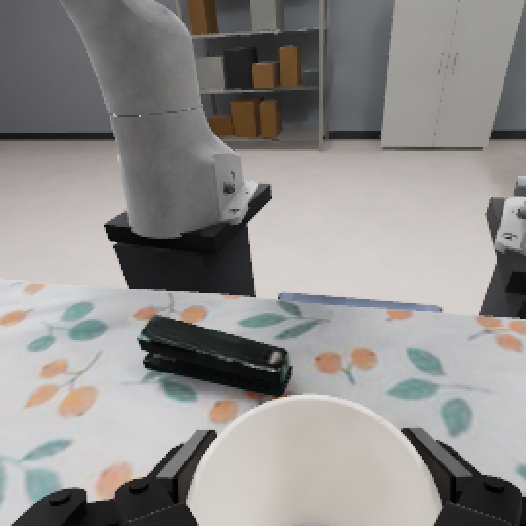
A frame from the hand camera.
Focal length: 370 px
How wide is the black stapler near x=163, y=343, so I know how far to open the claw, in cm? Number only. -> 4.2
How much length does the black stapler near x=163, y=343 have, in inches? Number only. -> 4.7
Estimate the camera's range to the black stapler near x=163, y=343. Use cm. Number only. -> 27.0
